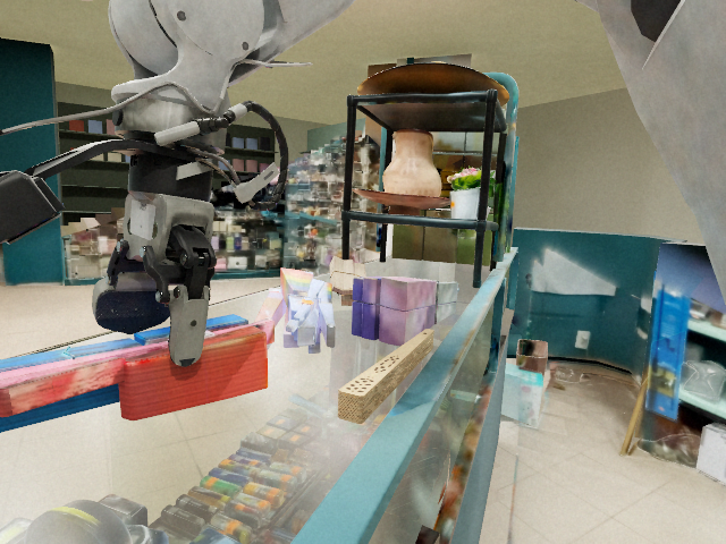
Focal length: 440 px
- How far do you reckon the beige wooden fan @ <385, 373> is from the copper-brown round dish @ <404, 204> in millimetres?
- 672 millimeters
- What is the distance between the camera and the copper-brown round dish @ <404, 204> in millimetres?
- 989 millimeters
- How far back from the lens is the beige wooden fan @ <385, 373> in millimetres?
- 365 millimeters
- how far away is the black rack @ <462, 112> from the camera in this shot
[millimetres]
- 981 millimeters
- How much is the distance from the black rack @ <462, 112> to point <361, 88> in millimetres?
- 237 millimeters
- Between point <11, 366> and point <233, 317>, how far is it in millimetres?
- 167 millimeters
